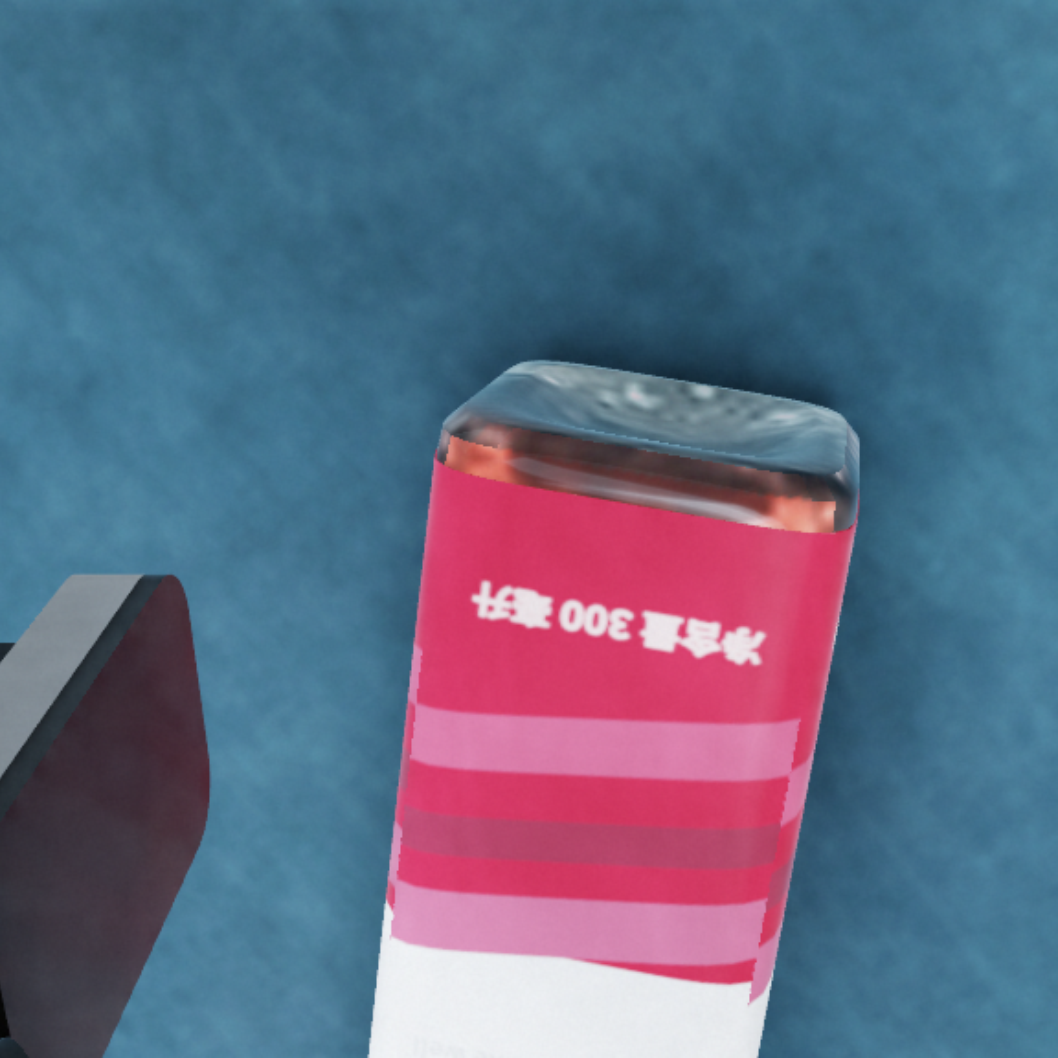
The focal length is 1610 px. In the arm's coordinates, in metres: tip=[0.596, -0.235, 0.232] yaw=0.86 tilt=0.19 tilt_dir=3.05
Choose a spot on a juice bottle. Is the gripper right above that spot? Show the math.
Juice bottle: pixel (640, 614)
Where the gripper would land: (814, 368)
Offset right in the image ≈ -0.020 m
Offset up in the image ≈ -0.023 m
Image right, in the arm's axes = (cos(yaw), sin(yaw)) = (cos(0.86), sin(0.86)) = (0.652, 0.758)
Image up, in the arm's axes = (-sin(yaw), cos(yaw)) = (-0.758, 0.652)
Move = offset right × image right + offset up × image up = -0.020 × (0.652, 0.758) + (-0.023) × (-0.758, 0.652) = (0.004, -0.030) m
Target = tip + move = (0.596, -0.235) + (0.004, -0.030) = (0.600, -0.265) m
Distance to move = √(0.004² + (-0.030)²) = 0.030 m
Lined up (within 0.02 m)? 0.030 ≥ 0.02, so no
